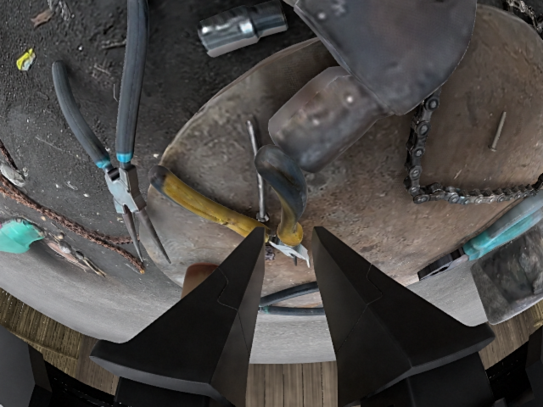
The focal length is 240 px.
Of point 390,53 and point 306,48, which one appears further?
point 306,48

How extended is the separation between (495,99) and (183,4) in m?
0.168

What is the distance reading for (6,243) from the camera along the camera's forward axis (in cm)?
29.9

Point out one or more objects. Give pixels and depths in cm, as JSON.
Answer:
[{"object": "yellow handled pliers", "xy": [292, 204], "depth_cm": 8.6}, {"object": "silver metal socket", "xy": [238, 22], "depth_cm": 8.5}, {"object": "grey pliers", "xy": [126, 180], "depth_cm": 12.2}, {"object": "teal handled pliers", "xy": [531, 209], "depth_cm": 12.3}, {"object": "rusty chain", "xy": [105, 237], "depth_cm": 30.4}]

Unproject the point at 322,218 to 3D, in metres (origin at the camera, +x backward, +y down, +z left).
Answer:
(-0.148, 0.009, -0.032)

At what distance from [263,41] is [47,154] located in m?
0.243

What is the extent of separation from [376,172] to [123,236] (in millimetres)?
334

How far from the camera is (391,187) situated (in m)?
0.128

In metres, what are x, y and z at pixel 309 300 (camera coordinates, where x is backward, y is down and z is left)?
(-0.261, 0.112, -0.044)

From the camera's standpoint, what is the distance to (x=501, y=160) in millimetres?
107

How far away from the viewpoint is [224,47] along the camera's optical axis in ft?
0.312

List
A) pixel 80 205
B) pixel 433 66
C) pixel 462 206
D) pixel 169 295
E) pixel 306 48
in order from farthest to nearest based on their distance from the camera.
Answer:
pixel 169 295 > pixel 80 205 > pixel 462 206 > pixel 306 48 > pixel 433 66

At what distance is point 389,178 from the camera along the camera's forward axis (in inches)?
4.84

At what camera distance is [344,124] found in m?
0.069

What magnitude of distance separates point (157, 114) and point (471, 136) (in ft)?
0.649

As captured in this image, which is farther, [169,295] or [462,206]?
[169,295]

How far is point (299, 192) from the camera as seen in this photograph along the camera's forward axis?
8.0cm

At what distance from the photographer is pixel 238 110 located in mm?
95
